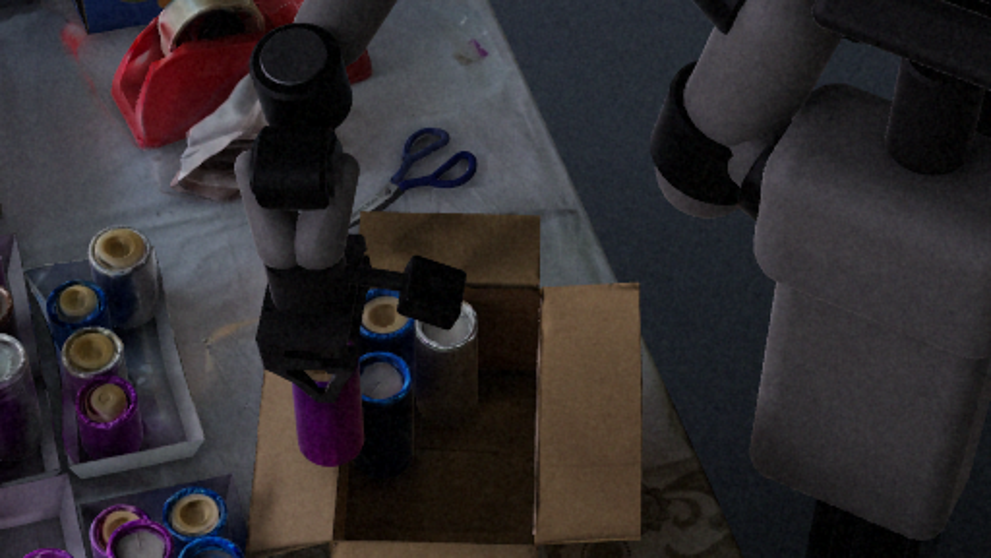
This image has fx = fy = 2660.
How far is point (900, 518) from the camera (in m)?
2.111
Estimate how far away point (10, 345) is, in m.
2.136
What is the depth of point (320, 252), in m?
1.827
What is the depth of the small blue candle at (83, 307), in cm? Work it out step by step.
Physical span ≈ 5.3 cm
Edge pixels: (48, 321), (108, 298)
Span in the image = √((108 - 48)² + (321 - 298)²) = 64 px
Depth = focal length × physical span / span in the image = 2660 × 5.3 / 64 = 220.3 cm
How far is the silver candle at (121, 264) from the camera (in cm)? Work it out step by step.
Physical span ≈ 9.2 cm
Edge pixels: (115, 225), (132, 327)
Span in the image = √((132 - 115)² + (327 - 225)²) = 103 px
Depth = focal length × physical span / span in the image = 2660 × 9.2 / 103 = 237.6 cm
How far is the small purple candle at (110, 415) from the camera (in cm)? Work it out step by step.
Physical span ≈ 5.0 cm
Edge pixels: (77, 421), (139, 411)
Span in the image = √((139 - 77)² + (421 - 411)²) = 63 px
Depth = focal length × physical span / span in the image = 2660 × 5.0 / 63 = 211.1 cm
